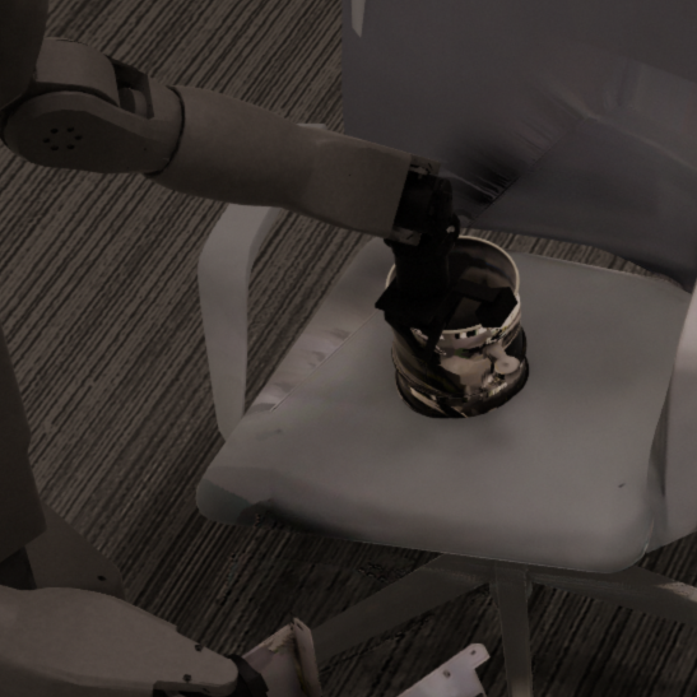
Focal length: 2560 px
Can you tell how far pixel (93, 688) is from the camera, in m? 1.91 metres
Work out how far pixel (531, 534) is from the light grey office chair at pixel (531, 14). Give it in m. 0.60 metres
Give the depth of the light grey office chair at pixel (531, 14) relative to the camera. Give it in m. 2.94 metres
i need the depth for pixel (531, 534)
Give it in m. 2.78 metres
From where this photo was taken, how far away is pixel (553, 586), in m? 3.21 metres
